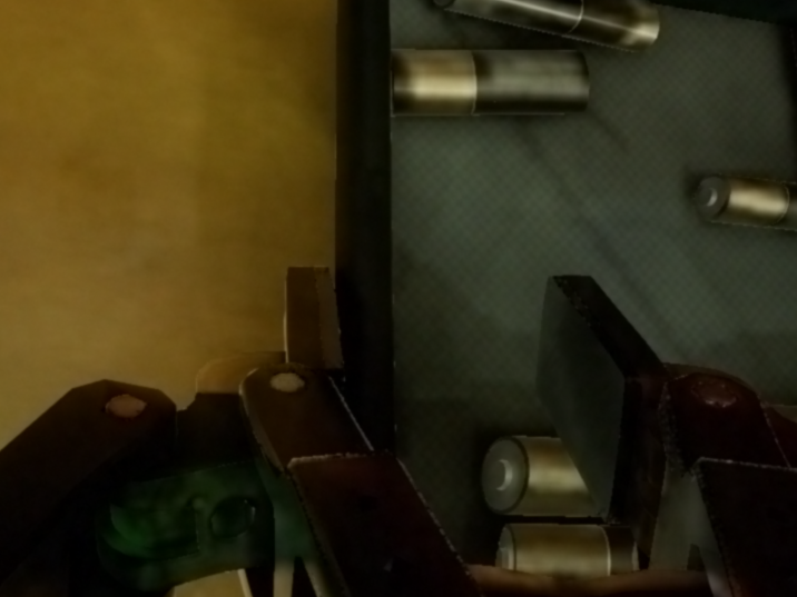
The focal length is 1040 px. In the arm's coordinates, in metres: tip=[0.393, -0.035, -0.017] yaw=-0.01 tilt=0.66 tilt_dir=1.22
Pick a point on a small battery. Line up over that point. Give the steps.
Small battery: pixel (748, 191)
Spot straight below the gripper: (349, 356)
Gap right in the image ≈ 0.092 m
Gap up in the image ≈ 0.041 m
Image right, in the arm's axes = (cos(yaw), sin(yaw)) = (cos(-0.01), sin(-0.01)) = (1.000, -0.010)
Image up, in the arm's axes = (-sin(yaw), cos(yaw)) = (0.010, 1.000)
Move = gap right · image right + gap up · image up = 0.092 · (1.000, -0.010) + 0.041 · (0.010, 1.000) = (0.092, 0.040) m
Target = tip + move = (0.393, -0.035) + (0.092, 0.040) = (0.485, 0.005) m
Length of the move = √(0.092² + 0.040²) = 0.100 m
Lined up to begin with (within 0.02 m)? 0.100 ≥ 0.02, so no
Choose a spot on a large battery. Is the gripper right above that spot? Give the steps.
Large battery: pixel (558, 70)
Spot straight below the gripper: (349, 356)
Gap right in the image ≈ 0.042 m
Gap up in the image ≈ 0.062 m
Image right, in the arm's axes = (cos(yaw), sin(yaw)) = (cos(-0.01), sin(-0.01)) = (1.000, -0.010)
Image up, in the arm's axes = (-sin(yaw), cos(yaw)) = (0.010, 1.000)
Move = gap right · image right + gap up · image up = 0.042 · (1.000, -0.010) + 0.062 · (0.010, 1.000) = (0.043, 0.062) m
Target = tip + move = (0.393, -0.035) + (0.043, 0.062) = (0.436, 0.027) m
Length of the move = √(0.043² + 0.062²) = 0.075 m
Lined up (within 0.02 m)? 0.075 ≥ 0.02, so no
